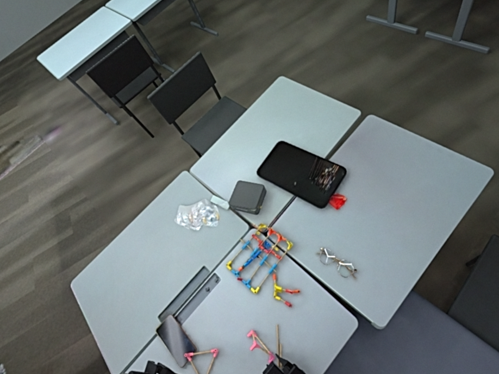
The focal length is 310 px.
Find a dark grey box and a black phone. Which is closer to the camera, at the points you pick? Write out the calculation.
Dark grey box: at (254, 194), depth ≈ 124.0 cm
Black phone: at (179, 336), depth ≈ 107.9 cm
Depths: 107.9 < 124.0
Closer to the camera: black phone
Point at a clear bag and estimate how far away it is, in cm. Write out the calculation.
Location: (185, 214)
Edge pixels: (173, 220), (218, 211)
Span in the image = √((218 − 173)² + (220 − 211)²) = 46 px
Real span ≈ 20.5 cm
Distance from the camera = focal length × real span ÷ span in the image = 310 × 20.5 ÷ 46 = 138.2 cm
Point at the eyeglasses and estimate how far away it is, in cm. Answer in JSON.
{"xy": [343, 268], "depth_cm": 104.6}
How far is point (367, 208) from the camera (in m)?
1.142
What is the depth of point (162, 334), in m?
1.099
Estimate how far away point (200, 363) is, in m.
1.028
